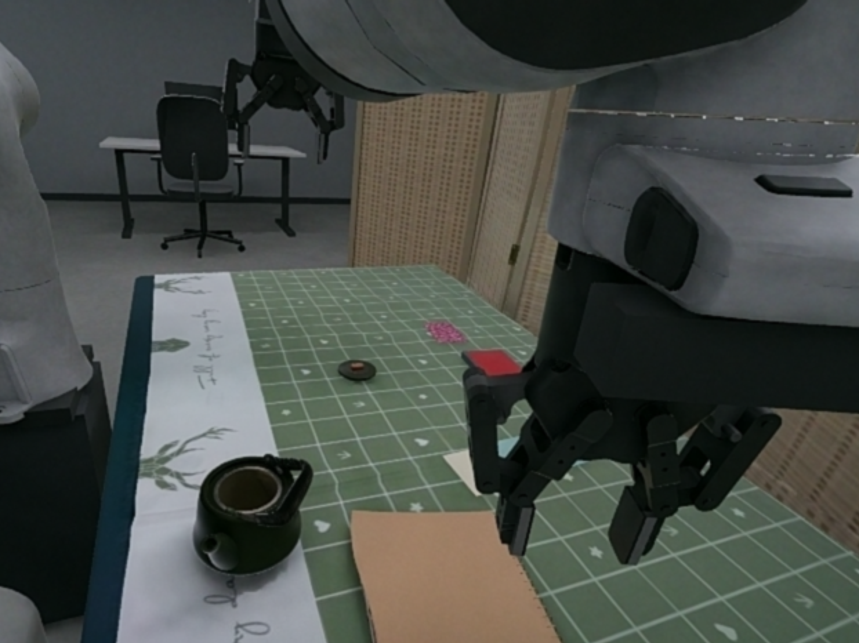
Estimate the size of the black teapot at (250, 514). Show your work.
Physical span ≈ 9.6 cm
Endpoints: (240, 575), (260, 457)
Apparent span = √((260 - 240)² + (575 - 457)²) = 120 px
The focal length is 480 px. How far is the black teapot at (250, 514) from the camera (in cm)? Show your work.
Depth = focal length × physical span / apparent span = 480 × 9.6 / 120 = 38.4 cm
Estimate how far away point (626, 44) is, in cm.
10.5
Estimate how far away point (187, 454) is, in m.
0.528
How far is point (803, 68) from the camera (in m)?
0.128
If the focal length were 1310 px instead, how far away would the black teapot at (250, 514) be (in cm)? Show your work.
Depth = focal length × physical span / apparent span = 1310 × 9.6 / 120 = 104.8 cm
